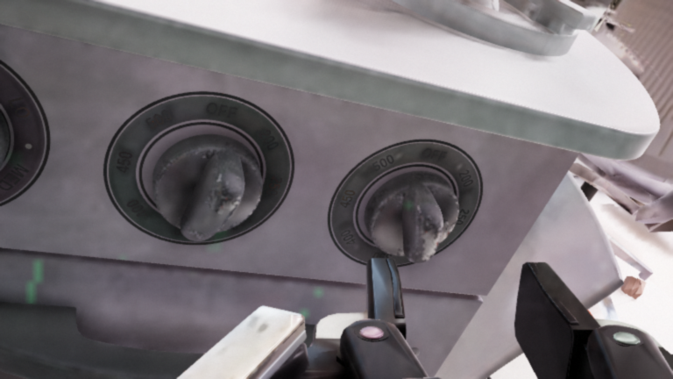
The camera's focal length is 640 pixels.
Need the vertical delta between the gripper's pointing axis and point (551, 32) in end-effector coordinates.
Approximately 2.3 in up.
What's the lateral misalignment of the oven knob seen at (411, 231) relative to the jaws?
0.2 in left, more or less.
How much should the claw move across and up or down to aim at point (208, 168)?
The move is 2.7 in left and 1.0 in up.
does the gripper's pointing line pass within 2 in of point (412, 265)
yes
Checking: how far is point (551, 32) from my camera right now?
10.8 in or so.
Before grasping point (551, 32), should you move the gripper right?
yes
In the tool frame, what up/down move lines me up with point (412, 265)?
The gripper's vertical error to point (412, 265), expressed in its own frame, is 1.1 in down.
